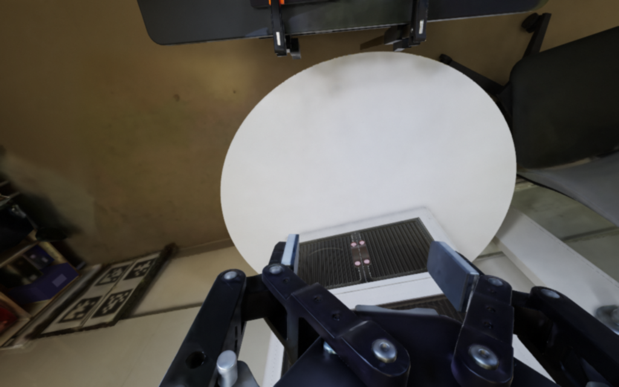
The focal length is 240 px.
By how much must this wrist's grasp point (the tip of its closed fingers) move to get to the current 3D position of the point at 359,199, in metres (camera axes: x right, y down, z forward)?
(0.124, -0.016, 0.601)

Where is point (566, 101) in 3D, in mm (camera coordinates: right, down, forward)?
(891, -319, 848)

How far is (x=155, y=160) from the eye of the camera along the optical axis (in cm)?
150.0

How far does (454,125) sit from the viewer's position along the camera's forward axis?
0.654 m

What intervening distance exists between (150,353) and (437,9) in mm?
1523

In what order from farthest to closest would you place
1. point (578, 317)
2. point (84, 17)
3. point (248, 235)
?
point (84, 17) > point (248, 235) > point (578, 317)

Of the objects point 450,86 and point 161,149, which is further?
point 161,149

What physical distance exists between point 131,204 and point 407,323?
200.4cm

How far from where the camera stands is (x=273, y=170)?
2.386 feet

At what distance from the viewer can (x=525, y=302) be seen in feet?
0.337

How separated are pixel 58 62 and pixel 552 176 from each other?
7.434 feet

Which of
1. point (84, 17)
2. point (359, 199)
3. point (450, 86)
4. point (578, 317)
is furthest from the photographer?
point (84, 17)

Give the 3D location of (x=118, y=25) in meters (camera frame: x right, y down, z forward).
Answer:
(-0.918, -0.805, 1.173)

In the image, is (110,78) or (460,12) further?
(110,78)

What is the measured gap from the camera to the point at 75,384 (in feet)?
3.471

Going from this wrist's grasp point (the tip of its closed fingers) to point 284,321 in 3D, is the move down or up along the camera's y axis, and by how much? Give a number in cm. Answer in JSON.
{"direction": "down", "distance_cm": 2.1}

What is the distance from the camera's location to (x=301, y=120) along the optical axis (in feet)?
2.151

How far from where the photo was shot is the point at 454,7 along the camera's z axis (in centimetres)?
37.4

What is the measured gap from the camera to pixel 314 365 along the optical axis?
0.067 m

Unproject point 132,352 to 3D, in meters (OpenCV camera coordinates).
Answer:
(-0.815, 0.729, 1.123)

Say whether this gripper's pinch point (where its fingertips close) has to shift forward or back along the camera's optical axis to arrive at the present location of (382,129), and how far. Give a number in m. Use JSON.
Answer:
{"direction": "forward", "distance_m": 0.497}

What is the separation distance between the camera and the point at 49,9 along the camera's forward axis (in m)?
1.149

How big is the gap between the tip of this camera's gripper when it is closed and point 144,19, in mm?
483

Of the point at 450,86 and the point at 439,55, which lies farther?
the point at 439,55

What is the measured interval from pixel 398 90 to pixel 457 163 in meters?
0.281

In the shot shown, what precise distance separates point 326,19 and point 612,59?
1.050m

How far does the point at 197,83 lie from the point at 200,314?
4.796ft
